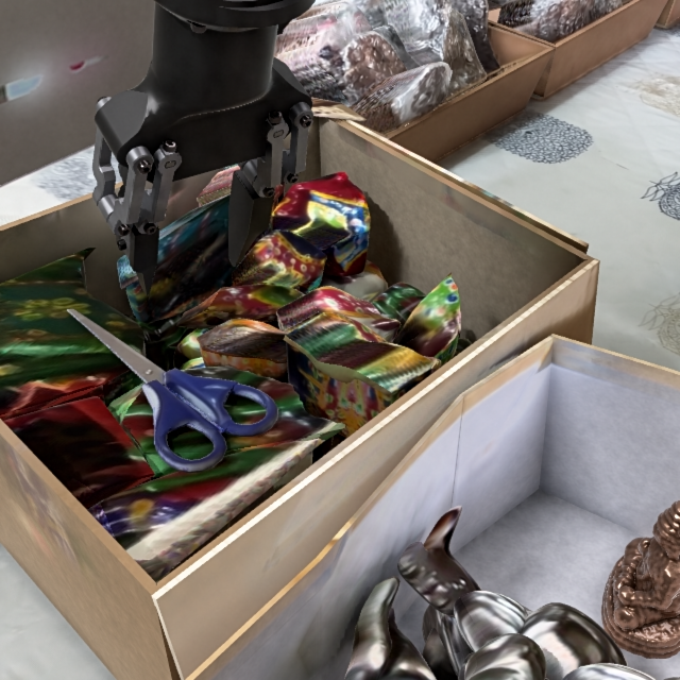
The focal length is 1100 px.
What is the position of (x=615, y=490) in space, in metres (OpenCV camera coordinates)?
(0.165, 0.090, 0.662)

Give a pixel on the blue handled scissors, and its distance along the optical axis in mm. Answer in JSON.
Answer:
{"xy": [207, 404], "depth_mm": 591}

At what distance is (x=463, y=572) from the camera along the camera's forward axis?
558mm

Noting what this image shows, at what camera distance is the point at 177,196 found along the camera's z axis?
0.74 meters

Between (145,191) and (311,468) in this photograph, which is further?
(311,468)

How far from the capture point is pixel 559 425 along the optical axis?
65.3cm

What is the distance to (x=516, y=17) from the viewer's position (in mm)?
1071

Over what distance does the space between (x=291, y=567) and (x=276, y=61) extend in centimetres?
23.6

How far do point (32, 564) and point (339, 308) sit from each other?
235 millimetres

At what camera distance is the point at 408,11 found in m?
0.99

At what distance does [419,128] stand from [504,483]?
0.39 metres

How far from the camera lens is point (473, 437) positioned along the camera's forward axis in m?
0.60

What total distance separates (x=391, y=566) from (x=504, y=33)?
0.66 meters

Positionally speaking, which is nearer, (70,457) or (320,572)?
(320,572)

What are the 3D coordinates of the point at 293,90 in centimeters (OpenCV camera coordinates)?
(-2.0, -10.8, 47.7)

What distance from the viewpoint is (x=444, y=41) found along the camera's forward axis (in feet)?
3.31

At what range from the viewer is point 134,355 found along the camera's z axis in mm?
625

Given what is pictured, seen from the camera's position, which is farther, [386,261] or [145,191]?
[386,261]
